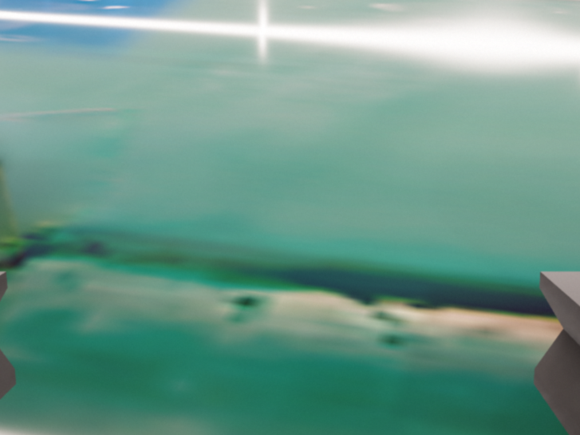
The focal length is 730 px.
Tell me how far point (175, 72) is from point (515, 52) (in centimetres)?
24.7

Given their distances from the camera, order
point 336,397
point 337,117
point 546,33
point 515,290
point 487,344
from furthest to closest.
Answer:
point 546,33 → point 337,117 → point 515,290 → point 487,344 → point 336,397

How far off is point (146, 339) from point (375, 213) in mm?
124

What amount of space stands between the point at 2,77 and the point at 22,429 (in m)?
0.346

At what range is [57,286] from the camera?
28.6 centimetres

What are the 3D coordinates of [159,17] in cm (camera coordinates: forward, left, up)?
(63.7, 11.1, 17.1)

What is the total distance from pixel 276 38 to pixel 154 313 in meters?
0.356

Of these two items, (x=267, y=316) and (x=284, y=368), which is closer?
(x=284, y=368)

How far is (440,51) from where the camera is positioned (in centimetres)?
53.9

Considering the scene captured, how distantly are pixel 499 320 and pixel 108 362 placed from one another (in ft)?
0.446

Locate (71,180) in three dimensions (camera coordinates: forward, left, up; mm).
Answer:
(367, 108, 18)

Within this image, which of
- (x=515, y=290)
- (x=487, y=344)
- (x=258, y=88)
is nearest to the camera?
(x=487, y=344)

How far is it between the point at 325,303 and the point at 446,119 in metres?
0.194

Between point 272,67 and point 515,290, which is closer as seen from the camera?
point 515,290

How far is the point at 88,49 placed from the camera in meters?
0.557

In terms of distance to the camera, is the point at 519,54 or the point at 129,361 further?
the point at 519,54

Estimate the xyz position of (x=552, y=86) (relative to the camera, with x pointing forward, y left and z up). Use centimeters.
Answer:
(46.8, -17.0, 8.5)

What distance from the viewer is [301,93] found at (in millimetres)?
466

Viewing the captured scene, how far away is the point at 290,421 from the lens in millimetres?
218

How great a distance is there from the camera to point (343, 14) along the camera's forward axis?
63.6 cm

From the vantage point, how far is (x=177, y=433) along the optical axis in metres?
0.216

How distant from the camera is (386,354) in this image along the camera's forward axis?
24.4cm

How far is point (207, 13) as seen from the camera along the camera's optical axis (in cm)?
64.8
